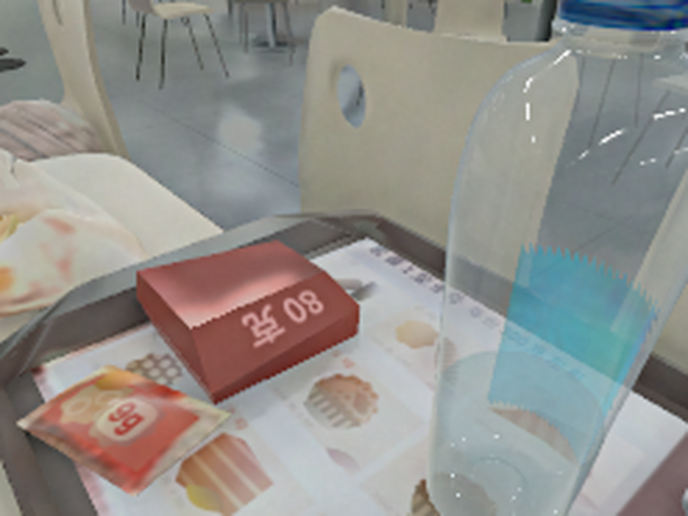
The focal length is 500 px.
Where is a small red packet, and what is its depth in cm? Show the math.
Position in the image: (123, 416)
Endpoints: (93, 471), (147, 379)
Size in pixels = √((147 − 93)² + (471 − 379)²) = 107 px
Physical size ≈ 5.6 cm
Distance from the camera = focal length × physical size ÷ size in pixels = 500 × 5.6 ÷ 107 = 26.2 cm
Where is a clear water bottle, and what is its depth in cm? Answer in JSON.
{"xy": [597, 118], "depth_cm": 10.5}
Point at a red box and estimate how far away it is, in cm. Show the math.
Position in the image: (238, 316)
Endpoints: (167, 342), (317, 267)
Size in pixels = √((317 − 167)² + (342 − 267)²) = 168 px
Physical size ≈ 10.1 cm
Distance from the camera = focal length × physical size ÷ size in pixels = 500 × 10.1 ÷ 168 = 30.1 cm
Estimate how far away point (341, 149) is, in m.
0.65
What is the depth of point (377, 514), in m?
0.23
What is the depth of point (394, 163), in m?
0.61
